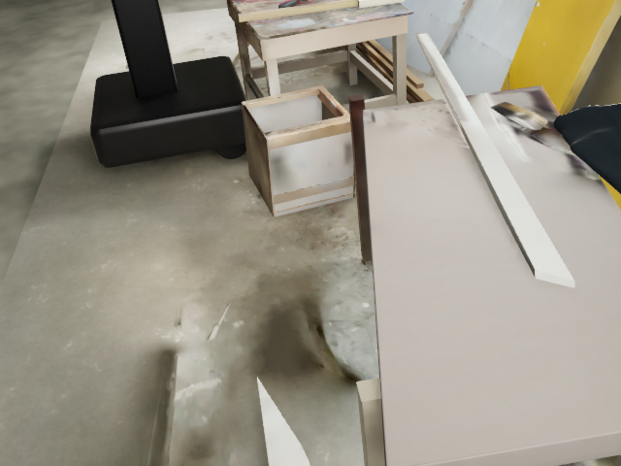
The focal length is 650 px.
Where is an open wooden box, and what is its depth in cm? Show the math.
Position in the image: (310, 161)
Opposite edges: (288, 92), (312, 207)
Size in the image = sqrt((312 - 288)^2 + (207 - 92)^2) = 117 px
Real size ≈ 42.7 cm
Depth = focal length * real size / size in the image = 650 * 42.7 / 117 = 237.2 cm
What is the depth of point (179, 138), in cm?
245.9
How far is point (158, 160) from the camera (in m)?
2.679
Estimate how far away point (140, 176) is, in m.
2.588
